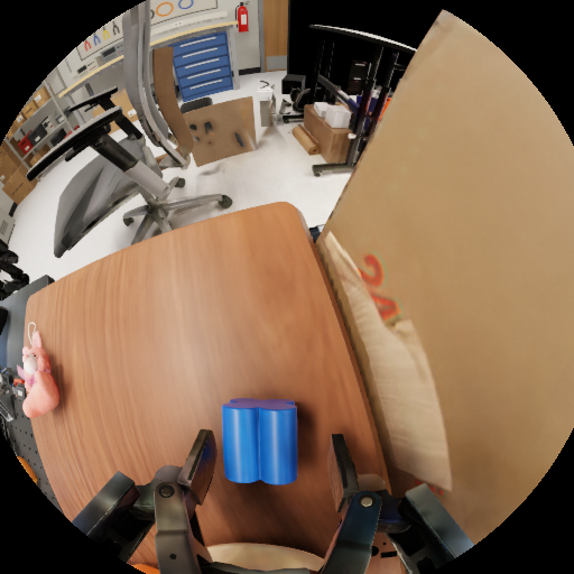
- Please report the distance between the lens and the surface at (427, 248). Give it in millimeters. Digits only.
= 92
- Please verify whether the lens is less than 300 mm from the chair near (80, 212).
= no
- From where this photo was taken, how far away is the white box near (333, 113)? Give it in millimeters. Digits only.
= 957
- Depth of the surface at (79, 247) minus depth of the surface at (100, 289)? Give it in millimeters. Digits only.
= 881
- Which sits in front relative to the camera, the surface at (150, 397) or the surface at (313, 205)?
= surface at (150, 397)
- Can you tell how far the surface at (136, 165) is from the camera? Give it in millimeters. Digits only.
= 430
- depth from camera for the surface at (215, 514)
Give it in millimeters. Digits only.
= 86
